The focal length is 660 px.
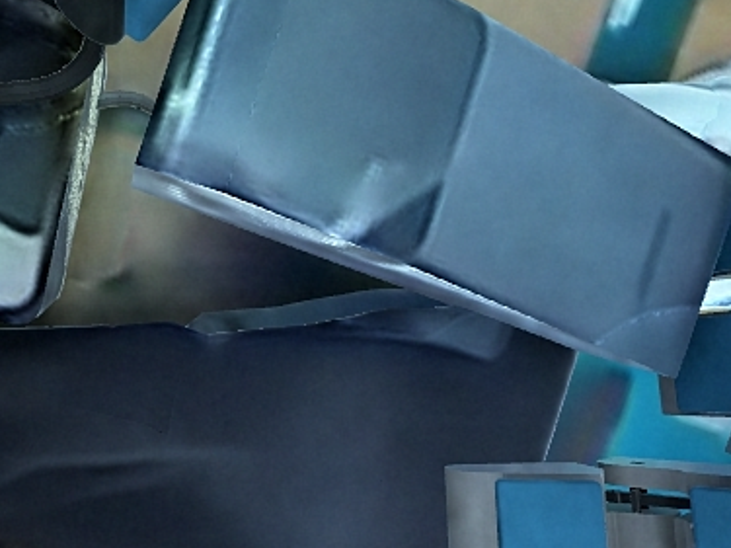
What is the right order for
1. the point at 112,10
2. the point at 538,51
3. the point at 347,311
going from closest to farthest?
the point at 112,10 → the point at 538,51 → the point at 347,311

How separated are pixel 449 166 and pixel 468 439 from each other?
3.38 inches

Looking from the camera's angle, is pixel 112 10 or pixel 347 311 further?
pixel 347 311

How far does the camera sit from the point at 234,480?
0.155m

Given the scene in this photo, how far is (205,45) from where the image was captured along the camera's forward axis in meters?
0.113

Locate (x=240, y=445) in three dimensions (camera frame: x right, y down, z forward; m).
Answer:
(-0.031, 0.042, 0.157)

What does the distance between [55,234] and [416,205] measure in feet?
0.259

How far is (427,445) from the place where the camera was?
0.179m

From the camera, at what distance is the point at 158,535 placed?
150 mm

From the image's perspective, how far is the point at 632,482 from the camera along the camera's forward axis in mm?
135

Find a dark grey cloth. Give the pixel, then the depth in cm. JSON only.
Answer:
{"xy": [281, 519], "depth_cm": 15.7}

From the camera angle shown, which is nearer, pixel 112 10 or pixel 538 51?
pixel 112 10

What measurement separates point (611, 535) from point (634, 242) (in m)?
0.061

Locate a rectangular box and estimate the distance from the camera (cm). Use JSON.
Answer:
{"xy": [599, 186], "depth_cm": 14.8}

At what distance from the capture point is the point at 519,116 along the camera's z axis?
5.37 inches

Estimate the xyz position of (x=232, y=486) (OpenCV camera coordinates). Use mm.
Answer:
(-32, 51, 155)

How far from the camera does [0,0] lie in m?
0.132

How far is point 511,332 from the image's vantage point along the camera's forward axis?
7.48 inches

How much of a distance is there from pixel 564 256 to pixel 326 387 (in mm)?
63
